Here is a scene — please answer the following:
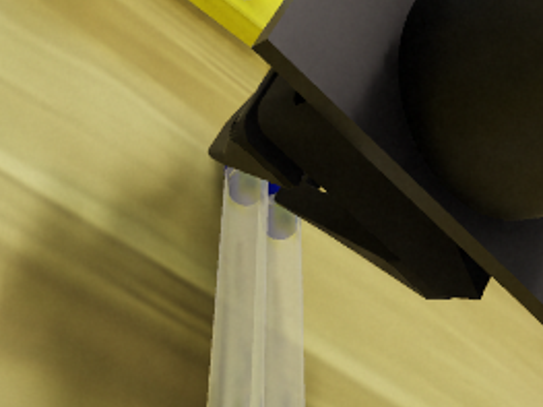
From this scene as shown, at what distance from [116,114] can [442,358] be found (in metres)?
0.17

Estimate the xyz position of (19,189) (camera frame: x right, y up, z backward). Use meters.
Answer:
(-0.067, 0.004, -0.206)

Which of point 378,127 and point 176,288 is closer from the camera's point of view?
point 378,127

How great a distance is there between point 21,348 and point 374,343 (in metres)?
0.16

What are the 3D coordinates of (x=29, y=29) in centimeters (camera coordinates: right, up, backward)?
(-7.7, 5.5, -24.5)

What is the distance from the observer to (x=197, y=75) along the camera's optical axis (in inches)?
12.23

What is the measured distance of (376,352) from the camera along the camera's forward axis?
30.1 centimetres

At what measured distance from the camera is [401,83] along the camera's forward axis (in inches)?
6.49

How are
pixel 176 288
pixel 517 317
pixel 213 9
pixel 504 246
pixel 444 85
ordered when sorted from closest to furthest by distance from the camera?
1. pixel 444 85
2. pixel 504 246
3. pixel 176 288
4. pixel 213 9
5. pixel 517 317

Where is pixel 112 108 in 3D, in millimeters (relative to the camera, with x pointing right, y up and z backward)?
(-52, 31, -256)

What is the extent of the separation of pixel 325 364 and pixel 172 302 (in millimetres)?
67

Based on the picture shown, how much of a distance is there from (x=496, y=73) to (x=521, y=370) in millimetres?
278

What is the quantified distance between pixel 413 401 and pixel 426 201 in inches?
6.02

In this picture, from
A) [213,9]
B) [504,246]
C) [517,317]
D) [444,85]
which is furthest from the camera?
[517,317]

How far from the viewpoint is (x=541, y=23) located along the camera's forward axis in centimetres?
13.7

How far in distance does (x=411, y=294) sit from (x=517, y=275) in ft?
0.57

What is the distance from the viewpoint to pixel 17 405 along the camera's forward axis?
6.76 inches

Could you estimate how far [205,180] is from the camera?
0.28 meters

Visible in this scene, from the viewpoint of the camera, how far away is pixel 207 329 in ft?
0.77

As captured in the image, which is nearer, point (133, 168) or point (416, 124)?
point (416, 124)

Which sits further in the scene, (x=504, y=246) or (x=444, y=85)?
(x=504, y=246)

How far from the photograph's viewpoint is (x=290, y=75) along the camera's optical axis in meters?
0.15

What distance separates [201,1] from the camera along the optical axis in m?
0.34
